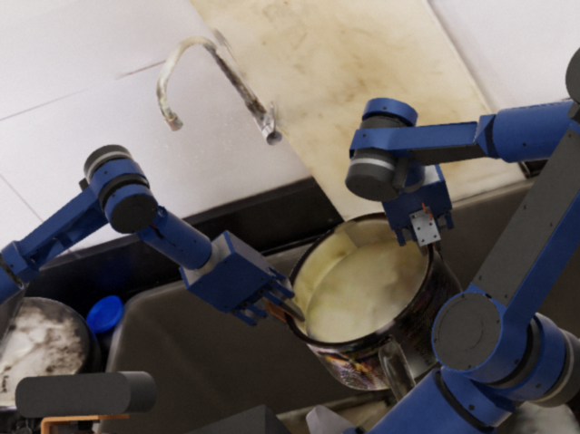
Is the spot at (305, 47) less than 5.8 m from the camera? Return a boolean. True
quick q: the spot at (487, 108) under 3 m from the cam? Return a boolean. True
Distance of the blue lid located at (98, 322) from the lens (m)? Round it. Approximately 2.8 m.
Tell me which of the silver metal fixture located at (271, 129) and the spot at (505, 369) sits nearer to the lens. The spot at (505, 369).
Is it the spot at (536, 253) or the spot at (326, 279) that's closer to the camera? The spot at (536, 253).
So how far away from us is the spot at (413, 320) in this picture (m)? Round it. Approximately 2.3 m.
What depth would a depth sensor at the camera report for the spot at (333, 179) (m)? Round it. Approximately 2.6 m.
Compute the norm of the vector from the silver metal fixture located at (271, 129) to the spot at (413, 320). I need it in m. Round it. Approximately 0.4 m.
